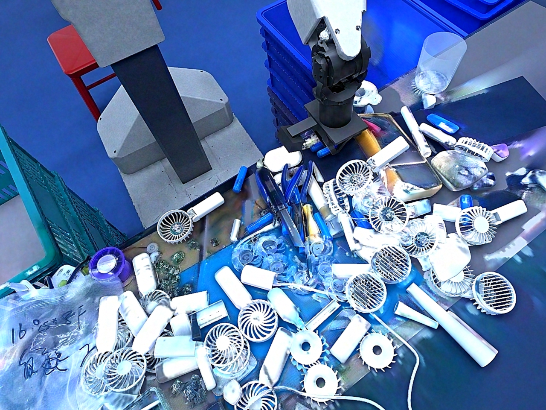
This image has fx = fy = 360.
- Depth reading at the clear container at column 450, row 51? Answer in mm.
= 729
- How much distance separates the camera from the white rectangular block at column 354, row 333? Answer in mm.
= 543
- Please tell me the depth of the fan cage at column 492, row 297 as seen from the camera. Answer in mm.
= 549
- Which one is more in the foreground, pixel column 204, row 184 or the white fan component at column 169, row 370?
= white fan component at column 169, row 370
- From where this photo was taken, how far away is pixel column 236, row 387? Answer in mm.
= 522
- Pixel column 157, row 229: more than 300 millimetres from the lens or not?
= yes
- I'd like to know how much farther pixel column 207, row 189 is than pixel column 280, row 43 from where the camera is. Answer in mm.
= 234
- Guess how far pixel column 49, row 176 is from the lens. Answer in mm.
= 1073
